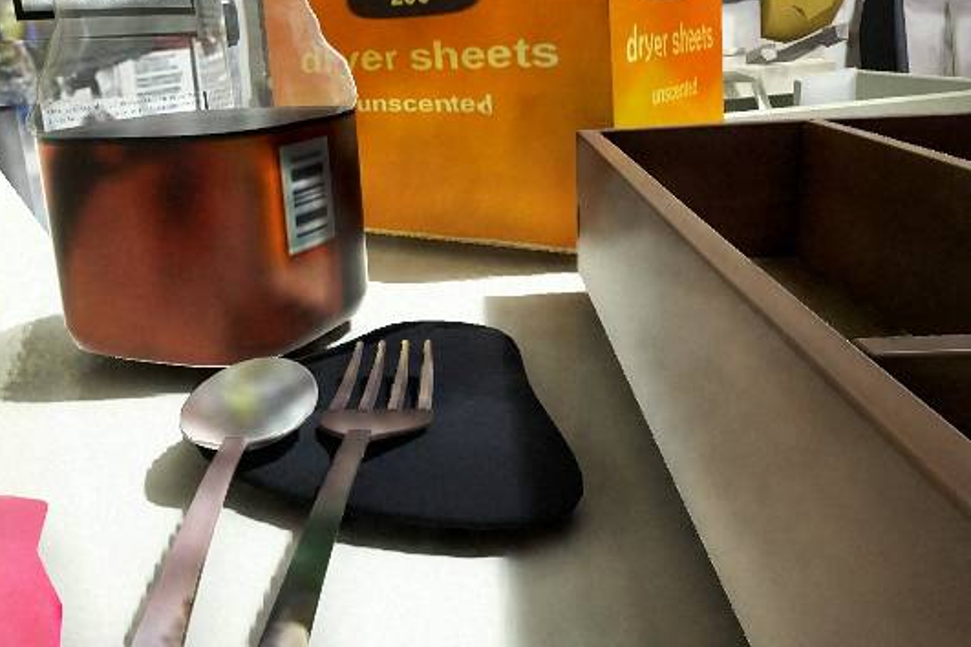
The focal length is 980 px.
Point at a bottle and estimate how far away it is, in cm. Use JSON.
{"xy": [152, 92], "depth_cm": 25.8}
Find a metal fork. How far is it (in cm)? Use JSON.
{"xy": [335, 492], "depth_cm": 17.5}
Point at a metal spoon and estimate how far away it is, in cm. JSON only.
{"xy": [242, 415], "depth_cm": 22.8}
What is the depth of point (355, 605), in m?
0.167
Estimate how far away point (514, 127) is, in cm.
38.7
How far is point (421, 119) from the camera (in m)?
0.419
